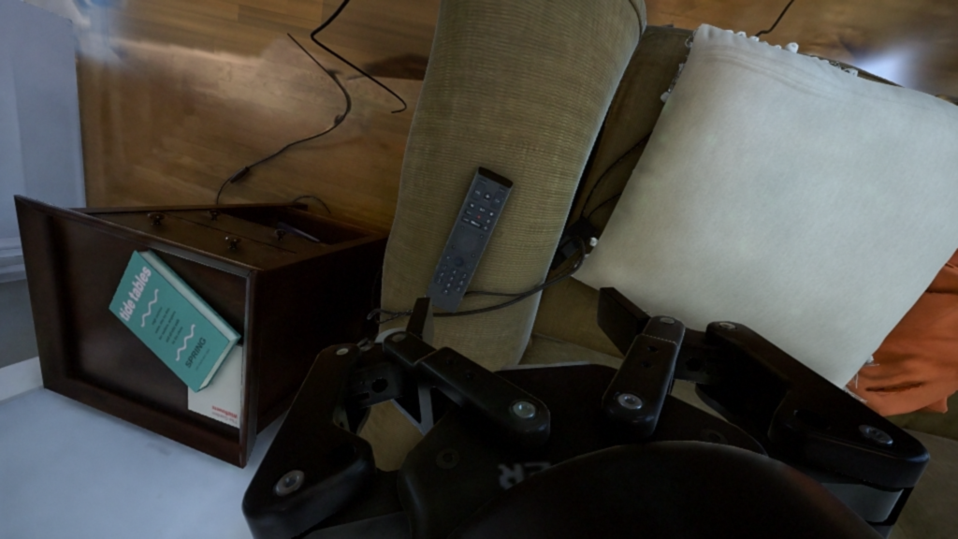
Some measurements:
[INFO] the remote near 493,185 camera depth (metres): 0.364
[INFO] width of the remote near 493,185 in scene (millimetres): 45
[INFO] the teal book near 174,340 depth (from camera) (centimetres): 57.0
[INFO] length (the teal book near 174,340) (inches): 9.4
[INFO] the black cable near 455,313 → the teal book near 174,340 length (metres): 0.549
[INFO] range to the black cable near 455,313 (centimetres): 42.6
